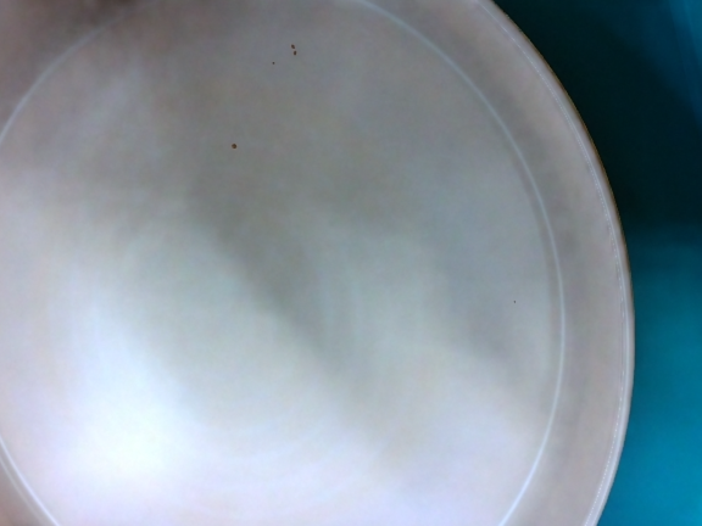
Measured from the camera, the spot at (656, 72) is 171 mm away.
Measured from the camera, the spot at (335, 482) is 183 mm away.
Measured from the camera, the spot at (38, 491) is 210 mm away.
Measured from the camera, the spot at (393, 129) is 172 mm away.
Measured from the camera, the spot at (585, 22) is 174 mm away.
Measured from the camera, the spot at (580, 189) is 151 mm away.
